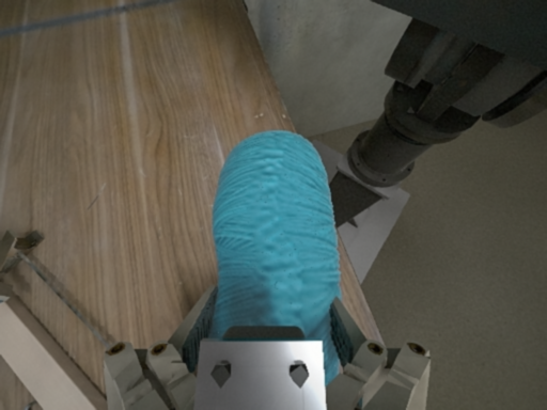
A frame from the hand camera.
Input: Report the horizontal and vertical correction that brings the gripper in line with the surface at column 233, row 44.
Output: 2.6 inches to the left; 12.6 inches up
Input: What's the left-right separation from the fingertips to the surface at column 16, row 219?
Output: 12.3 inches to the left
Input: Which way should I jog the tool to line it up with the surface at column 369, row 150, left or right?
Output: right
Input: how far do the fingers have to go forward to get to the surface at column 16, row 219
Output: 3.3 inches
Input: What forward distance along the approach axis separates the fingertips from the surface at column 233, row 44?
Output: 8.3 inches
